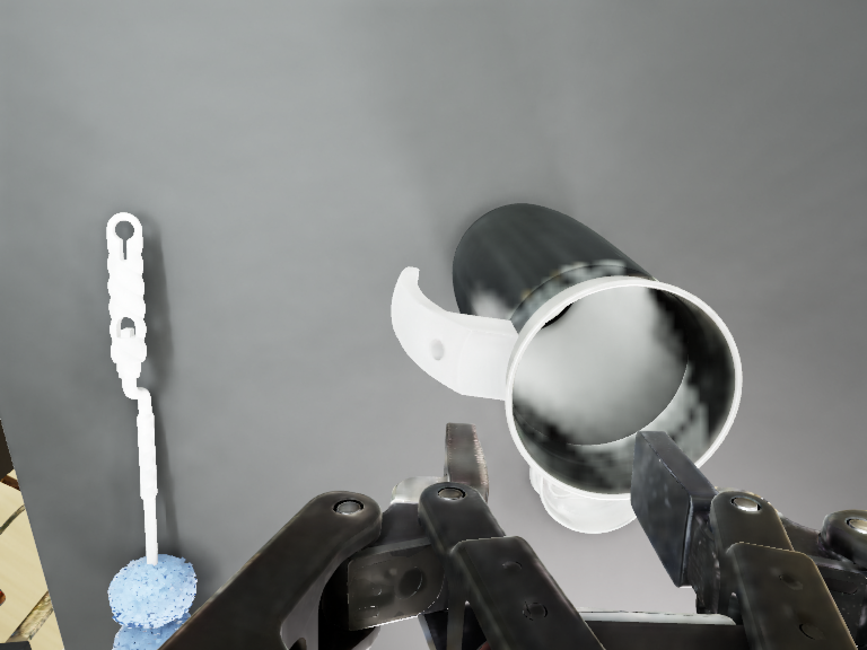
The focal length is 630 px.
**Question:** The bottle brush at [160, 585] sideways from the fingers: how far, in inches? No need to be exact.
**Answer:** Left by 9 in.

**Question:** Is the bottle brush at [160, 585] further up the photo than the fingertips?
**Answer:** Nope.

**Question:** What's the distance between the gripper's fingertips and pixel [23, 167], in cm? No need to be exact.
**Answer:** Approximately 41 cm.

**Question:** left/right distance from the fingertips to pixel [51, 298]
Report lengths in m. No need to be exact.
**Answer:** Left by 0.29 m.

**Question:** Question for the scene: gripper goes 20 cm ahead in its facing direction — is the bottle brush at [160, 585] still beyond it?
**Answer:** Yep.

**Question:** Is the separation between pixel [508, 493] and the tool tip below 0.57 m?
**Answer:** Yep.

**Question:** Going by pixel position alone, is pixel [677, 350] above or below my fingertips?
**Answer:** Above.

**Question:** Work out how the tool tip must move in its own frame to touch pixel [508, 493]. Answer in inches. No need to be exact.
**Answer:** Right by 1 in / down by 7 in / forward by 11 in.

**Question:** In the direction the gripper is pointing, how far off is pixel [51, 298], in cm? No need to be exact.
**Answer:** Approximately 27 cm.

